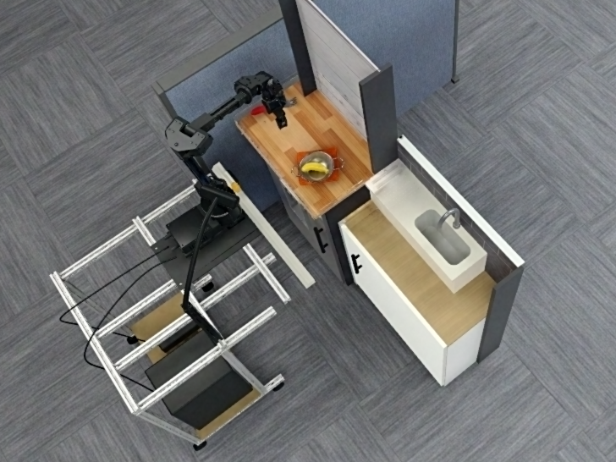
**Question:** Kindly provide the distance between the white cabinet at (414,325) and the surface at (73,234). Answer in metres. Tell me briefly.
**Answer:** Estimated: 1.40m.

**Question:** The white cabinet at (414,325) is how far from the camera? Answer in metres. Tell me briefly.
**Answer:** 1.99m.

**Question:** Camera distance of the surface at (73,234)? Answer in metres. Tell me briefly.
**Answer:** The depth is 2.72m.

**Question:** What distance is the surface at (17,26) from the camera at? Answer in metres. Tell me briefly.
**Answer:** I'd say 3.21m.

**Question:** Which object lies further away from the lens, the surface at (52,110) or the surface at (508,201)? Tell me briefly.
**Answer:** The more distant is the surface at (52,110).

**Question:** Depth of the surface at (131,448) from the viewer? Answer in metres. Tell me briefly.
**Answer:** It's about 2.35m away.

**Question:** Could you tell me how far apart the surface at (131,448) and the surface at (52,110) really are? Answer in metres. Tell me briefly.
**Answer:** Around 1.43m.

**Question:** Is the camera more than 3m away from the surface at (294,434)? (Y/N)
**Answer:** N.

